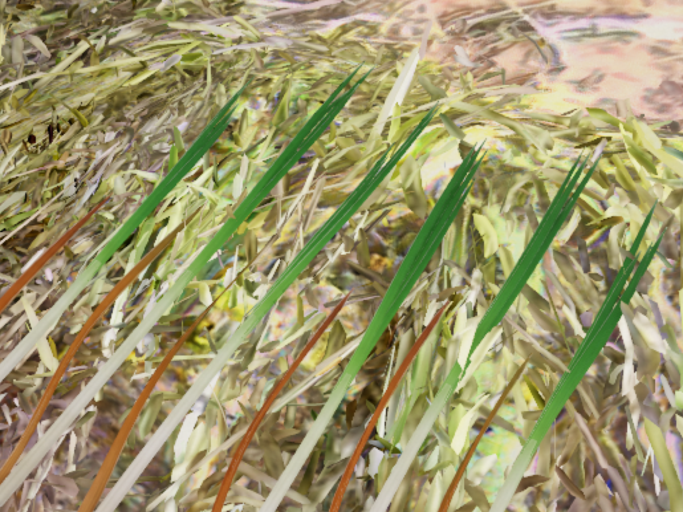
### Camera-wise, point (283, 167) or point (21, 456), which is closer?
point (21, 456)

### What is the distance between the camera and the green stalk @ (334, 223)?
roughly 71.0 cm

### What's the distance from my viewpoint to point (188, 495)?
roughly 65.2 cm

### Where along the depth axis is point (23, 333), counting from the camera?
roughly 67.5 cm

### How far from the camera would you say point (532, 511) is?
roughly 57.7 cm

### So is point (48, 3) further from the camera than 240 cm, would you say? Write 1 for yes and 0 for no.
0

